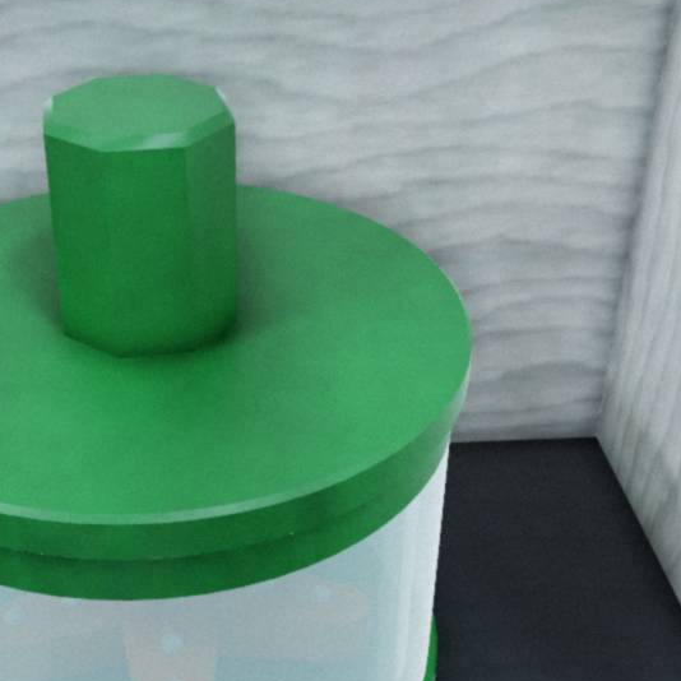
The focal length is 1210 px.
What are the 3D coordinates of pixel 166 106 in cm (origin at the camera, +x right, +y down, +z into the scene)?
(-1.7, -2.2, 11.5)

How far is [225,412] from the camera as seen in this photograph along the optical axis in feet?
0.368

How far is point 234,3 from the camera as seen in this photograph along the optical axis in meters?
0.152

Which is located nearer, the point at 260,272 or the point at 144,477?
the point at 144,477

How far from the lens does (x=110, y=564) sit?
0.336ft

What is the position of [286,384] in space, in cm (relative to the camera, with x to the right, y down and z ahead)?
(-0.5, 0.4, 11.6)

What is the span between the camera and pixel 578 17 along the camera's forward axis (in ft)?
0.519

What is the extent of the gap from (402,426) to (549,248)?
0.072 metres

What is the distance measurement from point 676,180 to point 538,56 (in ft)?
0.079

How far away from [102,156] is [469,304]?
0.271ft

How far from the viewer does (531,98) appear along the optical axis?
0.536 feet

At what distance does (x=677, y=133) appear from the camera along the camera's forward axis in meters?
0.159

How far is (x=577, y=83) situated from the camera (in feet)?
0.535

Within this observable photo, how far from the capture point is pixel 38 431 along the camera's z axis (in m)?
0.108
